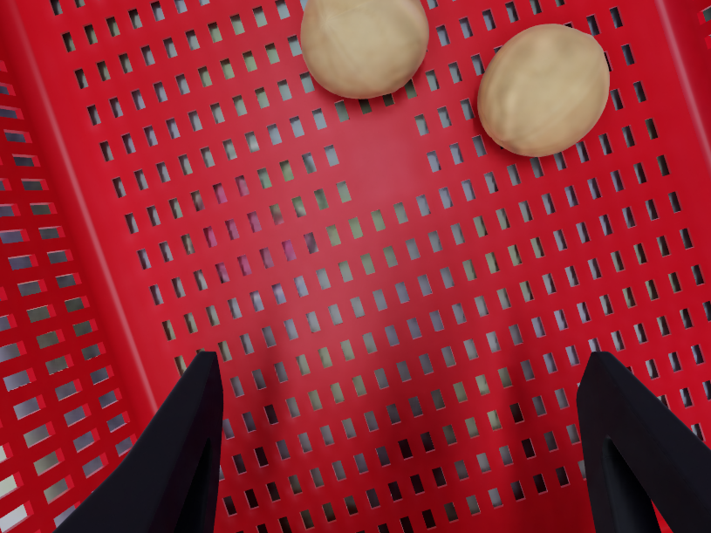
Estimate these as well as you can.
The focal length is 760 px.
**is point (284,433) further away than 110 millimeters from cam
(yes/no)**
Yes.

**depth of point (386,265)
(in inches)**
I'd estimate 9.3 inches.

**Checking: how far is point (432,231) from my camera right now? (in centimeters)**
Maybe 23.6 centimeters.

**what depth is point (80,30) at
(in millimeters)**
Looks like 234 millimeters.

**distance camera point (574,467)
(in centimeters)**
It's about 23.8 centimeters away.

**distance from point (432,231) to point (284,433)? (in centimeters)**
Roughly 7.8 centimeters.

